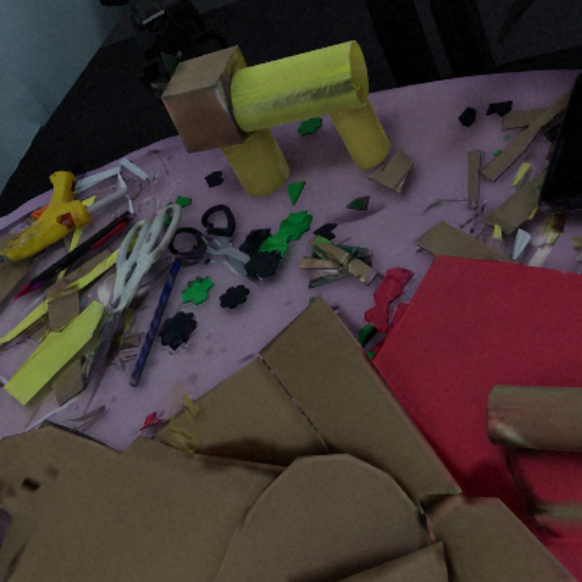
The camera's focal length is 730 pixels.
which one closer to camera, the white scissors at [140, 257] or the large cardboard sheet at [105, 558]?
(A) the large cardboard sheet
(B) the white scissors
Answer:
(A)
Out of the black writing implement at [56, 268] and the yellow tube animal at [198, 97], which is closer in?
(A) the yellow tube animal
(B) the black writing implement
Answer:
(A)
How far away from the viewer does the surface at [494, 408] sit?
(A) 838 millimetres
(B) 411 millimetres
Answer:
(B)
